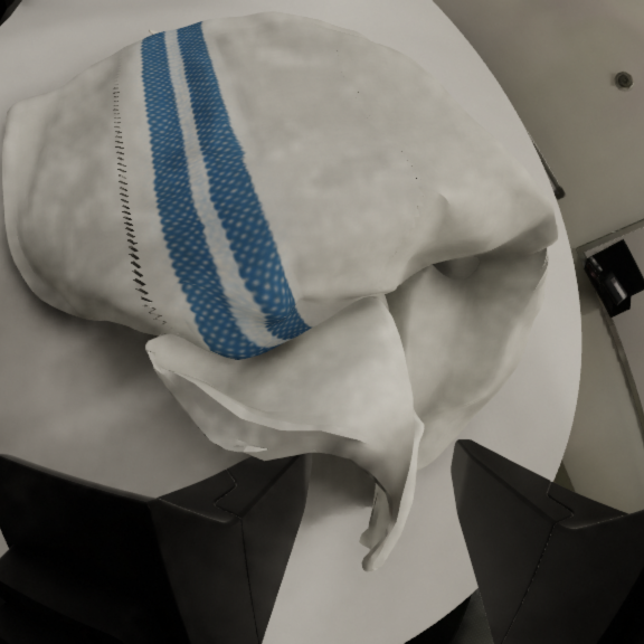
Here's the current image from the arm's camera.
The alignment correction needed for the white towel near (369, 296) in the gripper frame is zero centimetres left and four centimetres up.
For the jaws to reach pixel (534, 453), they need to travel thirteen centimetres right, ten centimetres down and seventeen centimetres forward.
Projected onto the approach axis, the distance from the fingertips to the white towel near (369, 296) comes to three centimetres.
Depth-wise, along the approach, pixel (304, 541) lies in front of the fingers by three centimetres.
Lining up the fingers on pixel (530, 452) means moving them thirteen centimetres right and ten centimetres down.
